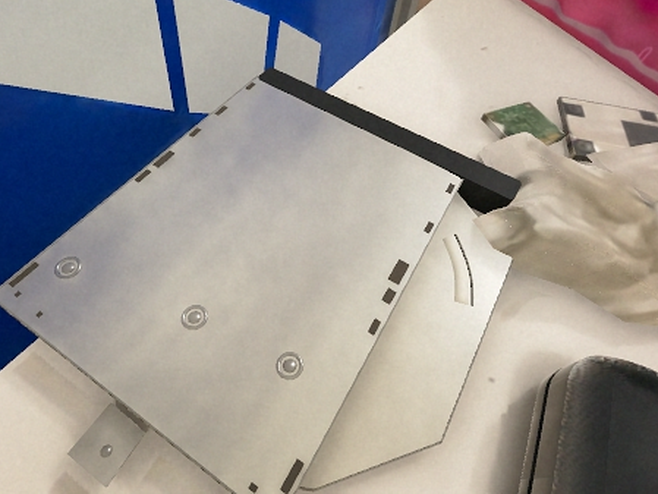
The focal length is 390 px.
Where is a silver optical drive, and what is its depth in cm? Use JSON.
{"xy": [191, 289], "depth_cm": 11.5}
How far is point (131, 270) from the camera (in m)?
0.117
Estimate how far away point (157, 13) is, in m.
0.141
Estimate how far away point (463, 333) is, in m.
0.122
